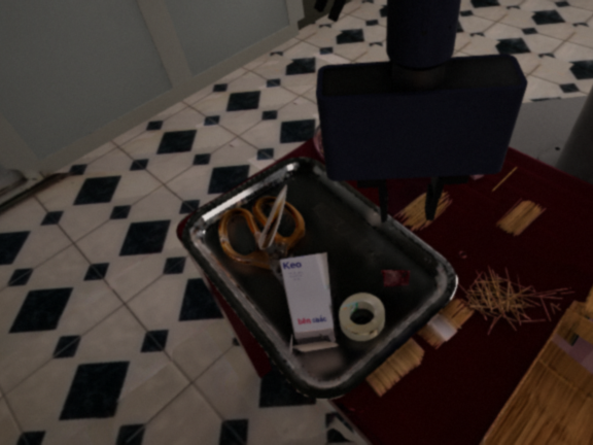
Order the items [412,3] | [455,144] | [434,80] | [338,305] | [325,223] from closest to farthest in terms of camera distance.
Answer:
[412,3] < [434,80] < [455,144] < [338,305] < [325,223]

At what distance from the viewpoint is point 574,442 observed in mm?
333

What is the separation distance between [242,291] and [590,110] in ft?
1.903

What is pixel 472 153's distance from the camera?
1.078 ft

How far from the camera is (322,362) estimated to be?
42.6 cm

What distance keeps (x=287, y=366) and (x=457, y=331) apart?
176mm

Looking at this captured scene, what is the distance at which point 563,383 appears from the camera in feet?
1.195

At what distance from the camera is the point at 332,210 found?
55.3cm

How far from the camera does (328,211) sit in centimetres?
55.3

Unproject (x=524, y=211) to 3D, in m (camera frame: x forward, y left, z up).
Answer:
(0.506, -0.284, 0.014)

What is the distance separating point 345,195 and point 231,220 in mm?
155

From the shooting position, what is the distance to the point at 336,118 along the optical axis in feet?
1.032

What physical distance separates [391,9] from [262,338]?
1.054 feet

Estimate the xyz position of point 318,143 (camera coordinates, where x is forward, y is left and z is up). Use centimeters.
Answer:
(64.7, -3.4, 12.0)

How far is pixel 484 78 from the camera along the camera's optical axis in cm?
29.3

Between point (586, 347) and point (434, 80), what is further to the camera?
point (586, 347)

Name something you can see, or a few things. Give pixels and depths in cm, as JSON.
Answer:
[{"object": "white cone", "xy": [268, 229], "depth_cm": 49.7}, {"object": "white glue carton", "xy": [317, 305], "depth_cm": 44.9}, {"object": "gold handled scissors", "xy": [260, 260], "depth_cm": 50.7}]

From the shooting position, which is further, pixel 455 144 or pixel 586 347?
pixel 586 347
